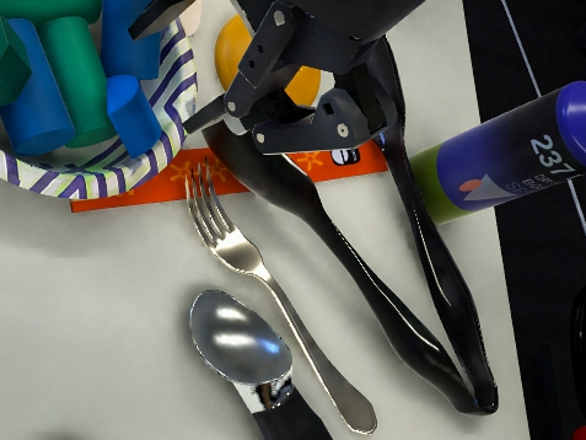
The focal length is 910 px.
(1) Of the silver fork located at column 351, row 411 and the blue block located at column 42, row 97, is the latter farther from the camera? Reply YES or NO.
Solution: NO
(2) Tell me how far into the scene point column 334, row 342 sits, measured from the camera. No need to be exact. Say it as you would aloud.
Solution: fifty-four centimetres
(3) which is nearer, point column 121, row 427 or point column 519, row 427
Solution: point column 121, row 427
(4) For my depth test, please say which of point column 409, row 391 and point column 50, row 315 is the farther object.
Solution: point column 409, row 391
